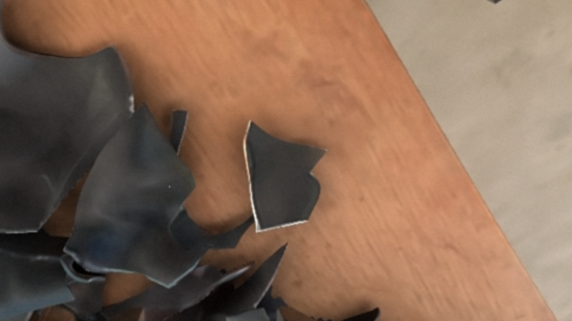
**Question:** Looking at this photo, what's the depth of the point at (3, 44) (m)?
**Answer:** roughly 0.222 metres

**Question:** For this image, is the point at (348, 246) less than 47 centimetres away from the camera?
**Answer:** yes

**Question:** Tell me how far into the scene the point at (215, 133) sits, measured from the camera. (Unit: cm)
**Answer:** roughly 25.4 centimetres

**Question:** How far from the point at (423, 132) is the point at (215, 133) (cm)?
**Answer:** roughly 8.2 centimetres

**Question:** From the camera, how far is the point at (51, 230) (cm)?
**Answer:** roughly 26.4 centimetres

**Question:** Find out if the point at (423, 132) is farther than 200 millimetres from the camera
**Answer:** yes

